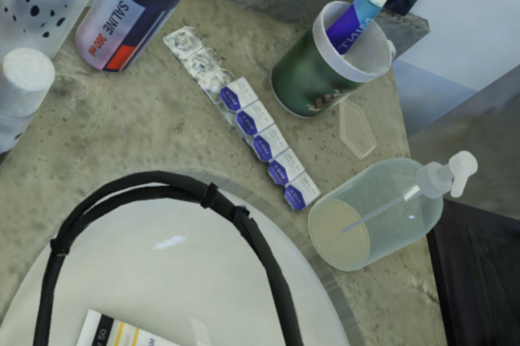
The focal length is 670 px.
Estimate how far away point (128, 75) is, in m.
0.64
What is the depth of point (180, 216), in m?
0.67
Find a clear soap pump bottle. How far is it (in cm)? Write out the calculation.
Location: (368, 229)
Endpoints: (375, 163), (414, 241)
Size in pixels = √((414 − 375)² + (241 − 163)²) = 87 px
Real size ≈ 7.6 cm
Distance from the camera = focal length × real size ÷ size in pixels = 670 × 7.6 ÷ 87 = 58.5 cm
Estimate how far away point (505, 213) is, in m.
1.47
